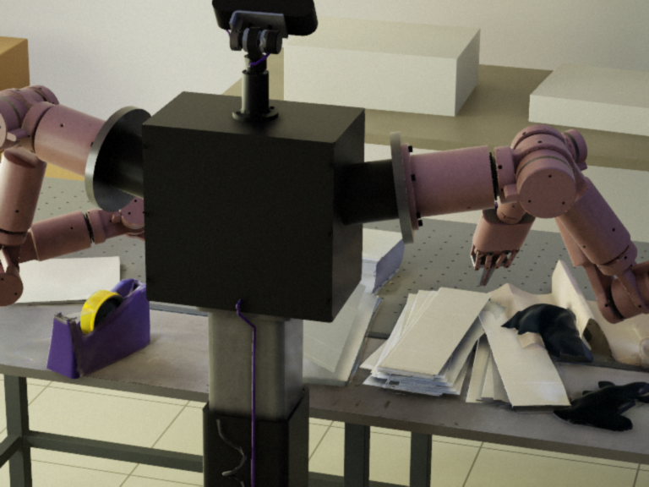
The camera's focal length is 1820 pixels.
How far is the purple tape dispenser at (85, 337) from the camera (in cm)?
323.7
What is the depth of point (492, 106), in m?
4.68
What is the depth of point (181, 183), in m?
2.66
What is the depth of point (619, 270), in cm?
278.4
